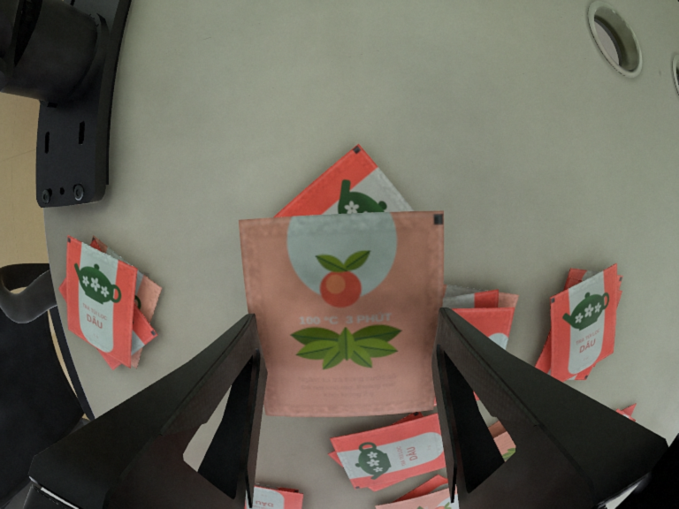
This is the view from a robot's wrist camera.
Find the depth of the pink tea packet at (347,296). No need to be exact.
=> The pink tea packet at (347,296) lies at roughly 10 centimeters from the camera.
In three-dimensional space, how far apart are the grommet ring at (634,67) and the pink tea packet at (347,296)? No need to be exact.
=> The grommet ring at (634,67) and the pink tea packet at (347,296) are 28 centimeters apart.
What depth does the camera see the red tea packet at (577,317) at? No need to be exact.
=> Relative to the camera, the red tea packet at (577,317) sits at a depth of 16 centimeters.
